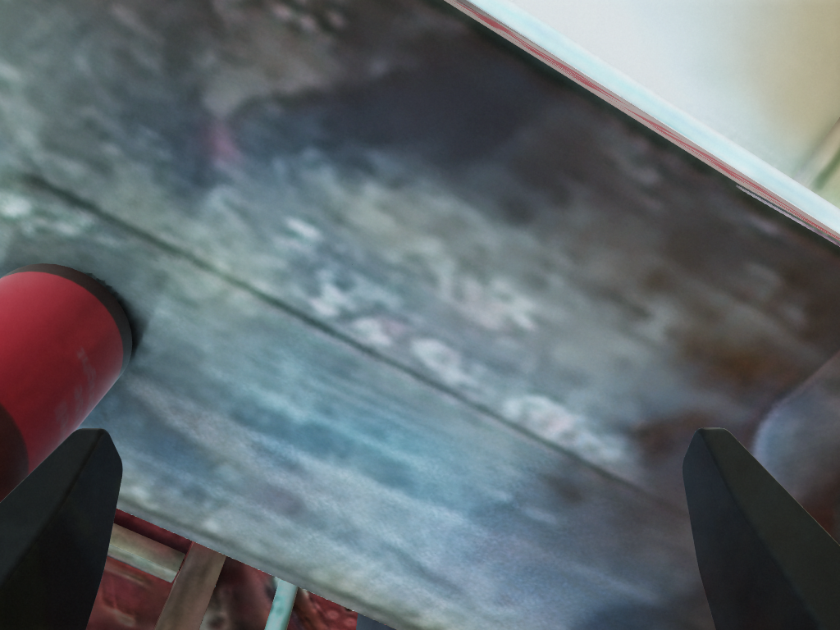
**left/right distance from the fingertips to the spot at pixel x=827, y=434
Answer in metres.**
Right: 0.172 m.

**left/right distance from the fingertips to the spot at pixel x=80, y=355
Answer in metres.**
Left: 0.110 m.

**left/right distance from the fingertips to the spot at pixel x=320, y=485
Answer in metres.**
Left: 0.040 m.

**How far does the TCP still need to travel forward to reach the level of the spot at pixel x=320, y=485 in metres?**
0.112 m.

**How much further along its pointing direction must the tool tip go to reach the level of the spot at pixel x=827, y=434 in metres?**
0.120 m.

